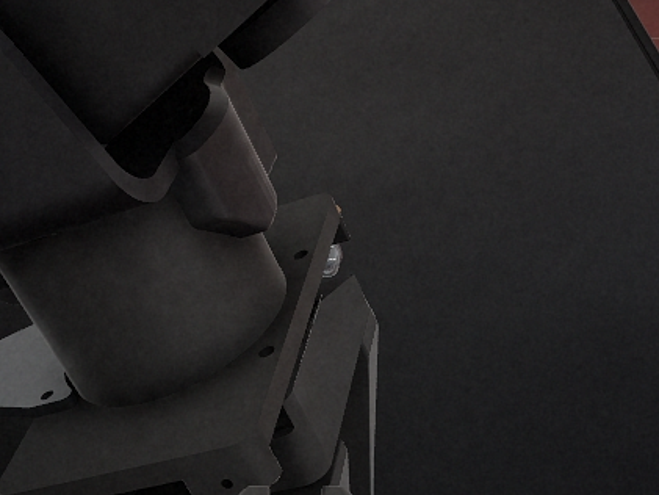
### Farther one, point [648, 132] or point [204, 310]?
Point [648, 132] is more distant.

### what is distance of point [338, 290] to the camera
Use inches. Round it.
Somewhere near 12 inches.

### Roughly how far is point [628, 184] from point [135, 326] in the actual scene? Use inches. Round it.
It comes to 14 inches.

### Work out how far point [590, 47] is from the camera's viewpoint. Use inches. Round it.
Looks like 27 inches.

